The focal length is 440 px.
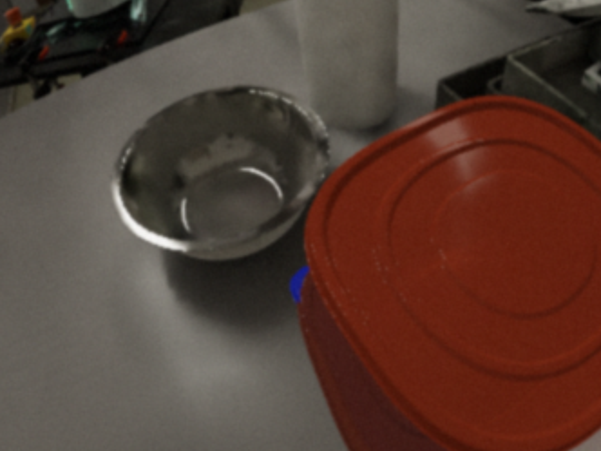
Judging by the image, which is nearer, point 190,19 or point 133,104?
point 133,104

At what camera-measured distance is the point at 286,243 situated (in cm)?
40.0

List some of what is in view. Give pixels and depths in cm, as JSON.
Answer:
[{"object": "steel bowl", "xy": [247, 167], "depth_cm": 45.8}]

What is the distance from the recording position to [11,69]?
0.790m

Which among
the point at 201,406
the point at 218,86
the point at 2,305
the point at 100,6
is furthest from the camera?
the point at 100,6

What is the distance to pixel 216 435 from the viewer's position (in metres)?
0.303

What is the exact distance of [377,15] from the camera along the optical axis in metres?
0.366

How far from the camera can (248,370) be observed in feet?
1.092

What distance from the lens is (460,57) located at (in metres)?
0.542

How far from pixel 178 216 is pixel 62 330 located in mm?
163

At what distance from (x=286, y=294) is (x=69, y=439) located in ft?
0.749

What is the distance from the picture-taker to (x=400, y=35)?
588mm

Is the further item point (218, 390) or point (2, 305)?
point (2, 305)

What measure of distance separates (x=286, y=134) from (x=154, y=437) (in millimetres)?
304

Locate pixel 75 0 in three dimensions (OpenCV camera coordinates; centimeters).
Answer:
(-48.3, -46.1, 75.0)

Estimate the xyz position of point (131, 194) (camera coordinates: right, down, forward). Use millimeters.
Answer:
(-156, -26, 381)

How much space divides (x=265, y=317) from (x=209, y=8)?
0.698m

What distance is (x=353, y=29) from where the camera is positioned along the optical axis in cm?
37.3
